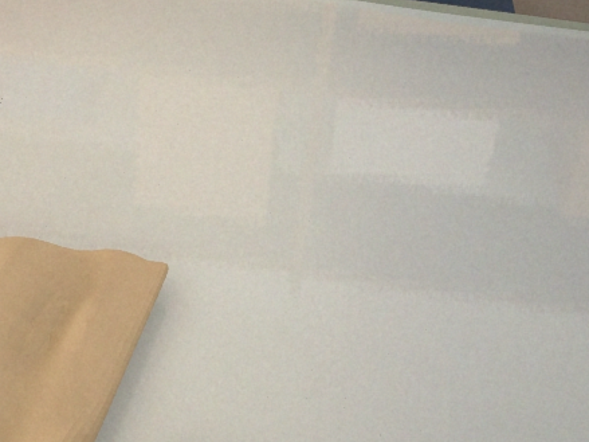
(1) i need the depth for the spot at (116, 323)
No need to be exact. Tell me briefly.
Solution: It's about 27 cm away.
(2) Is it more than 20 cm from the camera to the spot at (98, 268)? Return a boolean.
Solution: True
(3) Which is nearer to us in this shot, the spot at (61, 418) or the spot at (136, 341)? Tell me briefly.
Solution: The spot at (61, 418) is nearer.
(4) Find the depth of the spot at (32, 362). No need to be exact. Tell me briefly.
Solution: It's roughly 26 cm from the lens.
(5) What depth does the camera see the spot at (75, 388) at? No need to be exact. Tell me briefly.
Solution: The camera is 25 cm from the spot at (75, 388).
